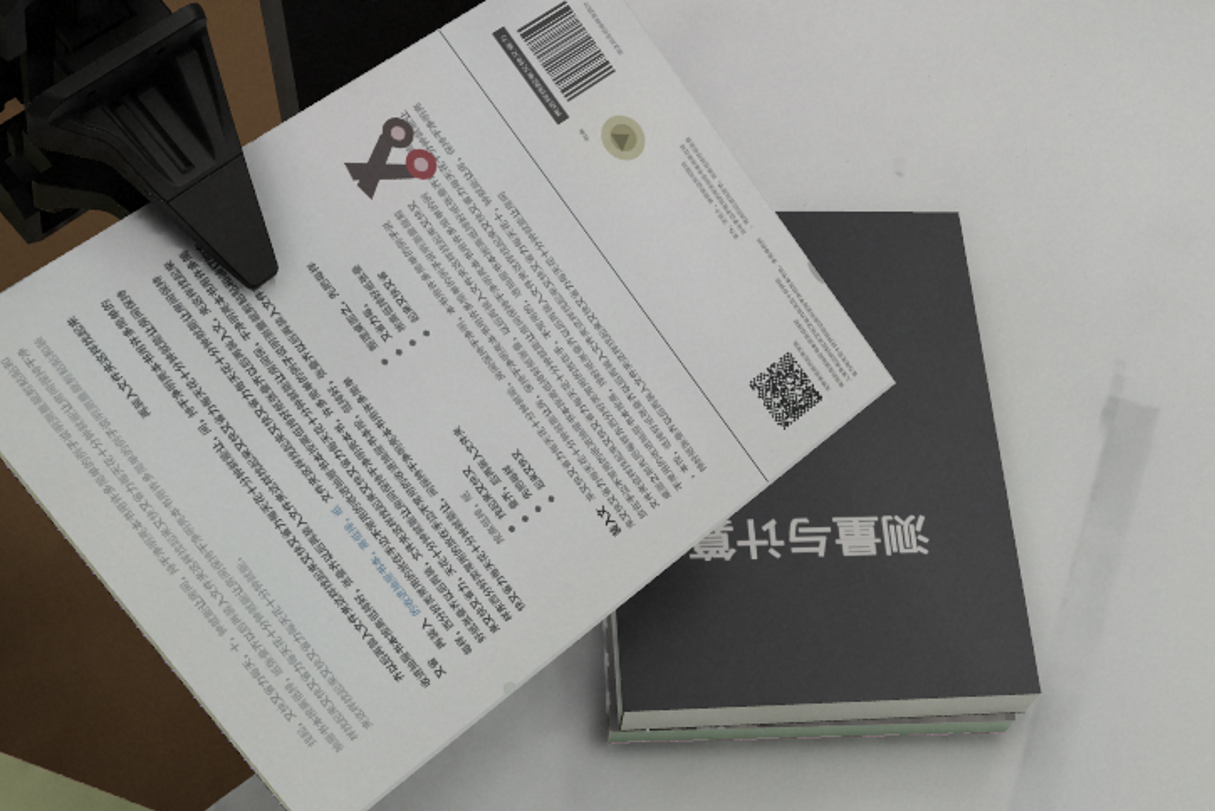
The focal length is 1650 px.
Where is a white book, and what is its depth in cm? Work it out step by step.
Location: (375, 432)
Edge pixels: (114, 599), (708, 119)
Size in the image = sqrt((708 - 114)^2 + (599 - 119)^2) = 764 px
True size ≈ 25.5 cm
Depth = focal length * true size / size in the image = 1650 * 25.5 / 764 = 55.1 cm
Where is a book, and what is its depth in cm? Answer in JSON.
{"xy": [779, 729], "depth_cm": 72.7}
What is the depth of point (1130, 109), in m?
0.908
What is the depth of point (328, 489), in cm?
51.0
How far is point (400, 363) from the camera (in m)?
0.523
